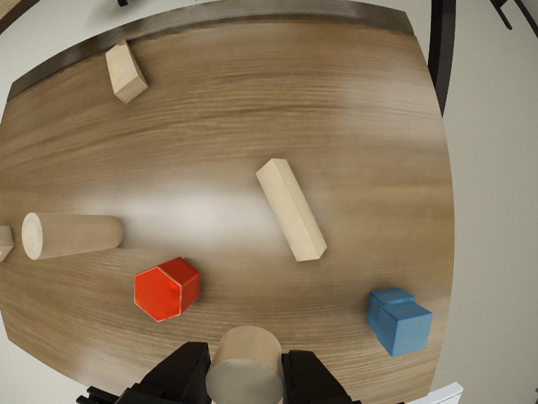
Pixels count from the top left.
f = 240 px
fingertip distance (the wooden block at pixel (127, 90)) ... 233 mm
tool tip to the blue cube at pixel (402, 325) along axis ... 33 mm
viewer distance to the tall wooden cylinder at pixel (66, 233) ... 114 mm
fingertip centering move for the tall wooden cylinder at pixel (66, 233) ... Left: 123 mm; up: 51 mm
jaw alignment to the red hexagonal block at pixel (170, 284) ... Left: 55 mm; up: 19 mm
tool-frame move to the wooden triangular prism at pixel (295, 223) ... Right: 28 mm; up: 59 mm; forward: 75 mm
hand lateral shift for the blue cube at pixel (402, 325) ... Right: 92 mm
